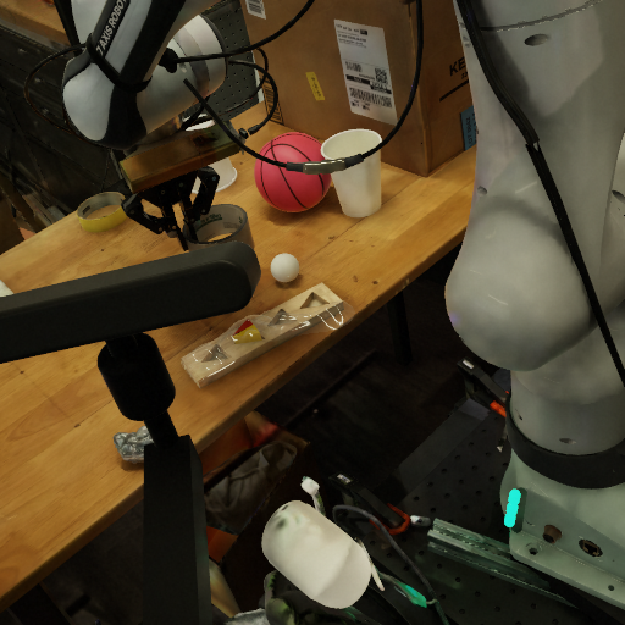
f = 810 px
How far does the camera sit from the spot at pixel (401, 61)?
Answer:
113.9cm.
How far does the camera sit from the wooden board at pixel (324, 304)?
Answer:
105.9cm.
How far does the camera sit from the yellow tape roll at pixel (111, 219)?
Answer:
130.2cm.
How far does the camera sit from the white ball at pixel (287, 272)?
Answer:
109.3cm.
How far does the camera sit from the spot at pixel (159, 150)?
Answer:
91.3cm.
How far does the camera sit from the spot at pixel (313, 311)?
Answer:
103.6cm.
Given the spot at pixel (584, 108) and the spot at pixel (451, 216), return the one closer to the camera.
Answer:
The spot at pixel (584, 108).
